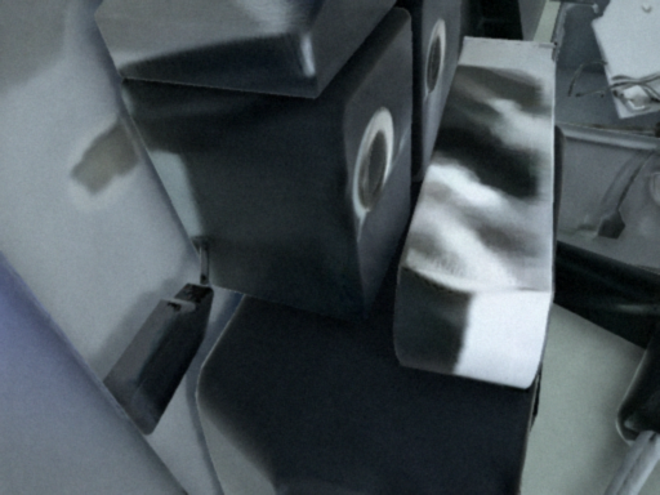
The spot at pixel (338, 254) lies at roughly 189 millimetres from the camera.
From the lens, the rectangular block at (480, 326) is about 166 millimetres away.
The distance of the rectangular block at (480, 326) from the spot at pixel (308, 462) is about 65 millimetres.
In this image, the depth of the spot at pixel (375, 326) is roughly 218 millimetres.
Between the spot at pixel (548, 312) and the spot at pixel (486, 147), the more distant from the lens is the spot at pixel (486, 147).
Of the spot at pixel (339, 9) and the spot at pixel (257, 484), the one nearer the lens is the spot at pixel (339, 9).
